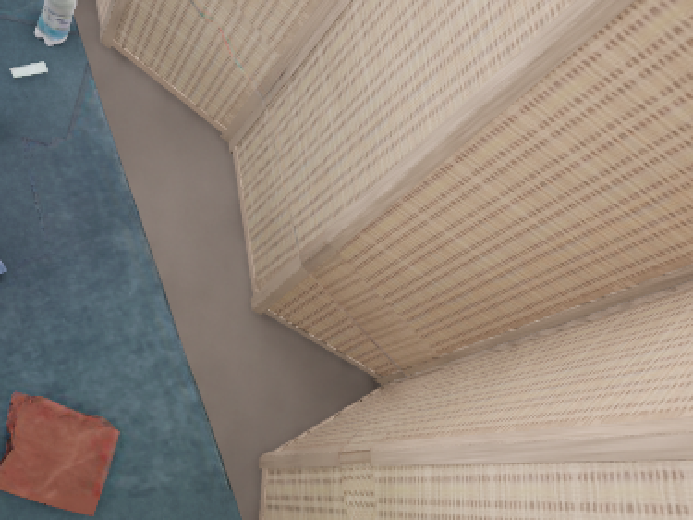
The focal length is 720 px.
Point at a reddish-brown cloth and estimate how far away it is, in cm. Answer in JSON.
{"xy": [63, 459], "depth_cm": 120.1}
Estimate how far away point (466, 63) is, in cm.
126.5
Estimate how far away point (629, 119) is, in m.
1.12
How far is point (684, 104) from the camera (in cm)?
106.1
